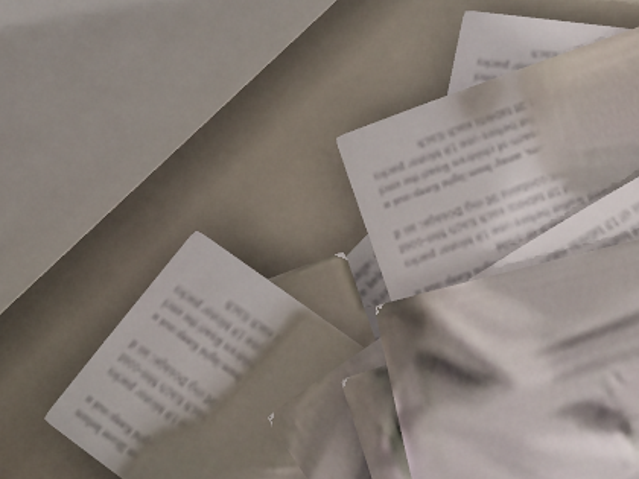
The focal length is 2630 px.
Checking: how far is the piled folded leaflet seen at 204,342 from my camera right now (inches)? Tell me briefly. Approximately 16.2 inches.
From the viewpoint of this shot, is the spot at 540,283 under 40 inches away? yes
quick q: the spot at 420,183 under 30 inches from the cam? yes
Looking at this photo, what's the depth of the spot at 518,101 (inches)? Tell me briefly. I'd say 16.6 inches.
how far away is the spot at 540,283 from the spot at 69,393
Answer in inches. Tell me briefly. Approximately 3.0 inches.
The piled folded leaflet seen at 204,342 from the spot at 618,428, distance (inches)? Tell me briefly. They're about 2.7 inches apart.
